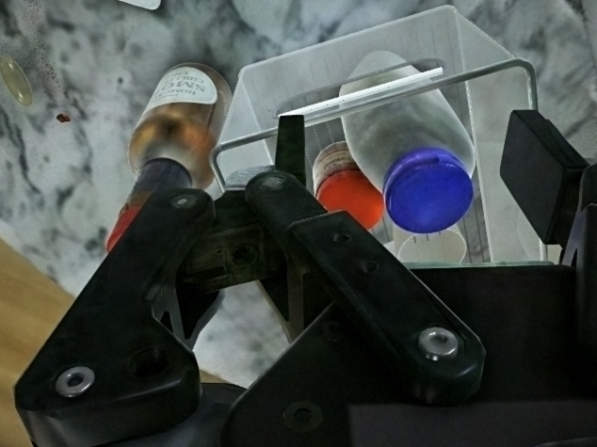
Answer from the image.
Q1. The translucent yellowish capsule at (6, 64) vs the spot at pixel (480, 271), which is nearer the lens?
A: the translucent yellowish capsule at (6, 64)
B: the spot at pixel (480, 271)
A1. B

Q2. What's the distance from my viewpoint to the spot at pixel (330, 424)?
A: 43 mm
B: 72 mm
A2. B

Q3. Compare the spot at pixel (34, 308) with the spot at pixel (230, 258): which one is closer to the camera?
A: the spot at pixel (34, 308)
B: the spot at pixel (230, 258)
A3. B

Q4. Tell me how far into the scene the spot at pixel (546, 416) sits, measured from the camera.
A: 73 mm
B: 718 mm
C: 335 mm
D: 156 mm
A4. A

